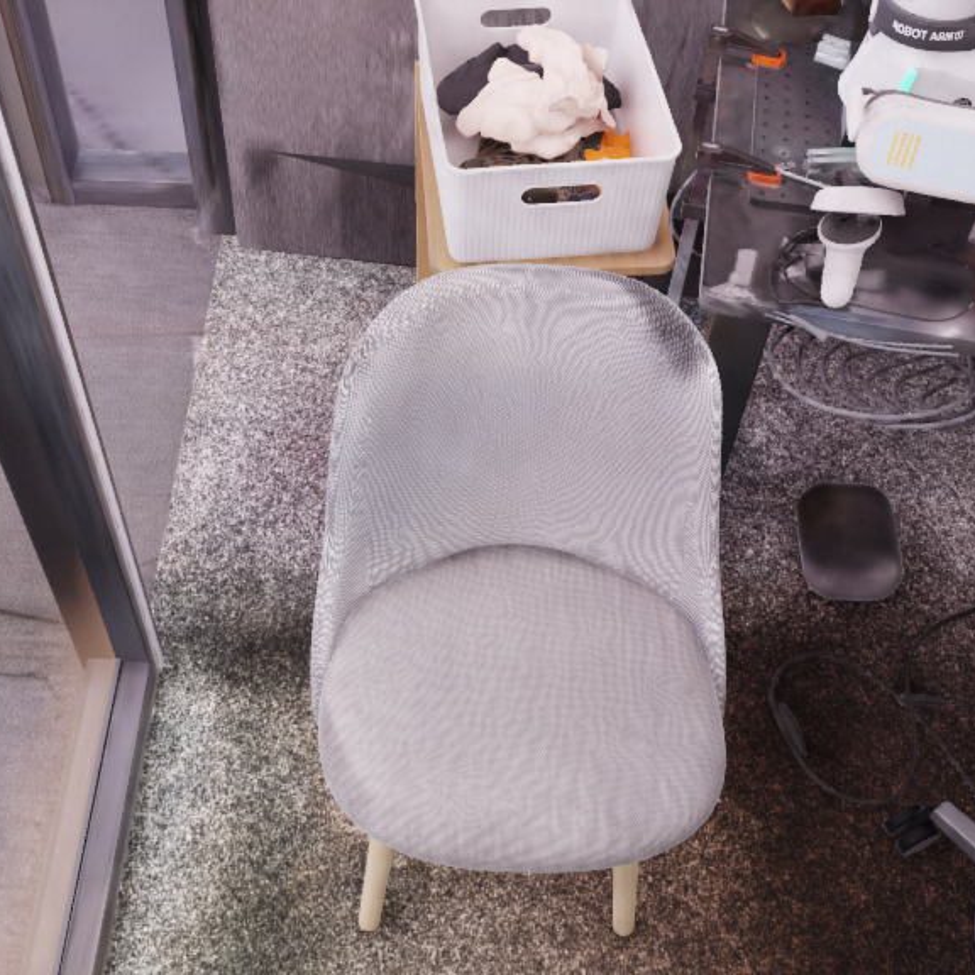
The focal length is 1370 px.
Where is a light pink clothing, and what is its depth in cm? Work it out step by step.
Position in the image: (566, 92)
Edge pixels: (489, 76), (609, 113)
Apparent span = sqrt((609 - 489)^2 + (113 - 76)^2) = 126 px
Physical span: about 16.3 cm
Distance = focal length * physical span / apparent span = 1370 * 16.3 / 126 = 177.2 cm
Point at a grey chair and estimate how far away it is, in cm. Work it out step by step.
Position in the image: (495, 402)
Edge pixels: (517, 264), (517, 871)
Apparent span = 871 - 264 = 607 px
Physical span: about 65.7 cm
Distance = focal length * physical span / apparent span = 1370 * 65.7 / 607 = 148.3 cm
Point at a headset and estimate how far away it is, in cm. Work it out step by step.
Position in the image: (957, 154)
Edge pixels: (929, 194), (946, 101)
Apparent span = sqrt((946 - 929)^2 + (194 - 101)^2) = 95 px
Physical span: about 9.7 cm
Distance = focal length * physical span / apparent span = 1370 * 9.7 / 95 = 139.9 cm
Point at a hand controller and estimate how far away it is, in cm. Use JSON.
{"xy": [840, 224], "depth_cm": 148.1}
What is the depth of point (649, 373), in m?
1.52
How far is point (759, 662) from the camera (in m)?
2.18
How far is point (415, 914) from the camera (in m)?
1.95
